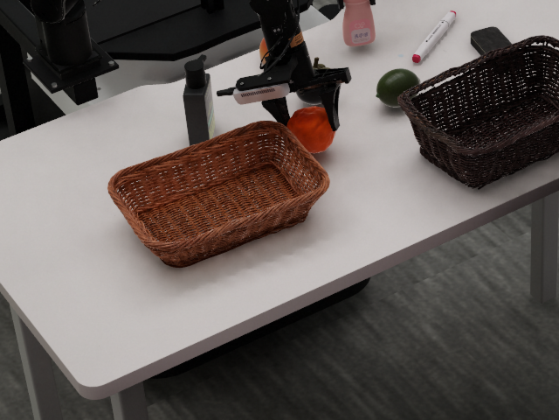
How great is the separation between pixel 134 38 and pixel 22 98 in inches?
13.44

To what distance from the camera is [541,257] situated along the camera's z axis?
3.57 meters

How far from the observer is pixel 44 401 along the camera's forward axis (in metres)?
3.07

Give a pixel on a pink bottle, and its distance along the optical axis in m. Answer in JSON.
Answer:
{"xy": [360, 24], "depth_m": 3.015}

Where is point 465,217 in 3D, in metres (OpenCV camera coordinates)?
(0.274, 0.011, 2.683)

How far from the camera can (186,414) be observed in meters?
3.47

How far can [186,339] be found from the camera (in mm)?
2517

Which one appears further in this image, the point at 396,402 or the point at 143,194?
the point at 396,402

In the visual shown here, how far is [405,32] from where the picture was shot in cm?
308.7

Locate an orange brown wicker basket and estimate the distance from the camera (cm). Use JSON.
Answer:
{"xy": [199, 243], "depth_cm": 258.7}

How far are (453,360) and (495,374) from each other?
89 mm

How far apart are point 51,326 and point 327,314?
1189 millimetres

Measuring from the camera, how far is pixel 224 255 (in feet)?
8.71

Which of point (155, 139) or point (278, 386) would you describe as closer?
point (155, 139)

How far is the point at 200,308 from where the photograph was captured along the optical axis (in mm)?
2565

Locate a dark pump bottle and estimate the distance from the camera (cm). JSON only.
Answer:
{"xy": [197, 78], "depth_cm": 280.3}

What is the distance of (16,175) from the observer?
2847mm

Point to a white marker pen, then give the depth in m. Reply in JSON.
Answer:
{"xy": [438, 34], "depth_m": 3.049}

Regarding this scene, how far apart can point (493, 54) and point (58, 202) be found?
27.92 inches

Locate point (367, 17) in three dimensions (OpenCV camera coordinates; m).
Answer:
(0.145, -0.318, 3.009)
